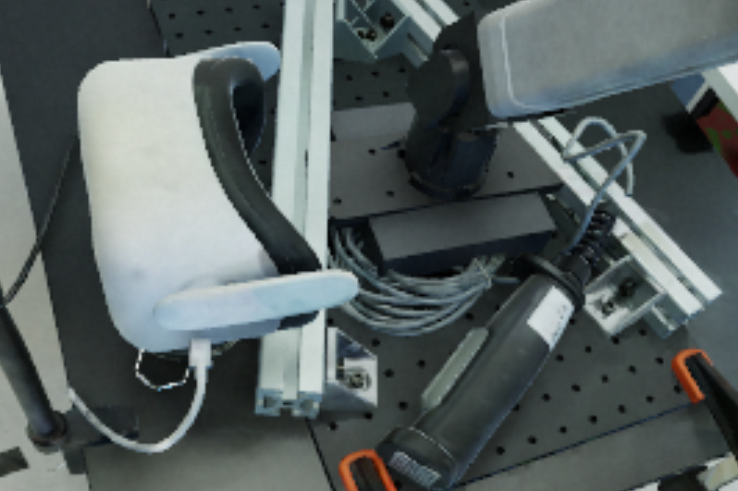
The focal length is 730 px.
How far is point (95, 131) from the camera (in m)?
0.37
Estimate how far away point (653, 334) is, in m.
0.56
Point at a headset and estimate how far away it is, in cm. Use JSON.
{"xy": [165, 256], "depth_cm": 34.6}
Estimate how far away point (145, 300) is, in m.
0.35
